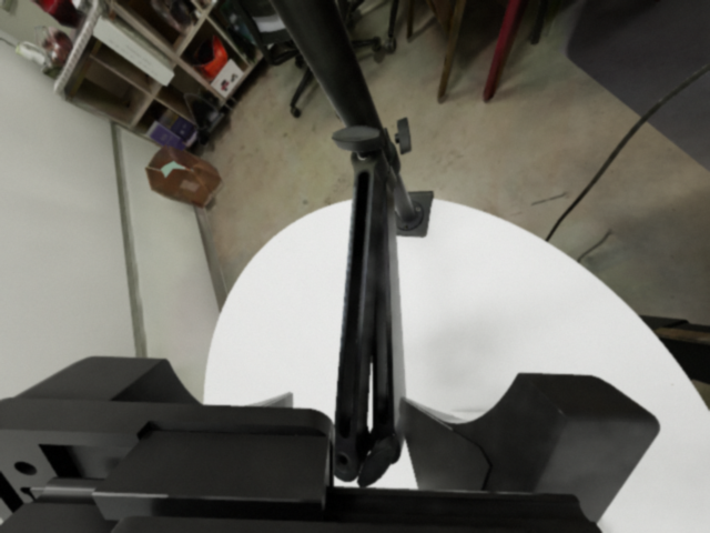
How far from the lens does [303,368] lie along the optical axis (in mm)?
443

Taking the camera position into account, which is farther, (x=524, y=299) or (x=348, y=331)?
(x=524, y=299)

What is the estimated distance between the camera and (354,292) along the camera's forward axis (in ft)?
0.528

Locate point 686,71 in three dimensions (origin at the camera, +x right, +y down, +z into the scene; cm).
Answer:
(119.8, -70.4, 74.2)

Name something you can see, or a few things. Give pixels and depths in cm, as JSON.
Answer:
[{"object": "desk chair", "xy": [388, 42], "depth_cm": 121.4}, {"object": "black metal stand", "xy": [382, 309], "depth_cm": 18.6}]

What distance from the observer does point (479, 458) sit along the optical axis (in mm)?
58

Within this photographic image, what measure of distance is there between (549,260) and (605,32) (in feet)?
4.377

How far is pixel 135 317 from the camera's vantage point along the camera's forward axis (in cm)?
108.8

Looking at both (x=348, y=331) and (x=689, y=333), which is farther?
(x=689, y=333)

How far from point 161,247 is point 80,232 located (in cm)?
34.1

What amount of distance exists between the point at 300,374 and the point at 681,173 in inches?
55.52

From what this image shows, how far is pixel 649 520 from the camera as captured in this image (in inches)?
9.27

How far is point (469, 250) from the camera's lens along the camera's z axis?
0.341 meters

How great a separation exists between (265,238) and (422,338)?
143.6 centimetres

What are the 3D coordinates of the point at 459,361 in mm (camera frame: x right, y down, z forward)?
(168, 152, 328)

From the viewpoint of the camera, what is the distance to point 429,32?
1164mm

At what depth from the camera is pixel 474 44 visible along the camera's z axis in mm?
1057

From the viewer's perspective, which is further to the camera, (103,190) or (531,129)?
(103,190)
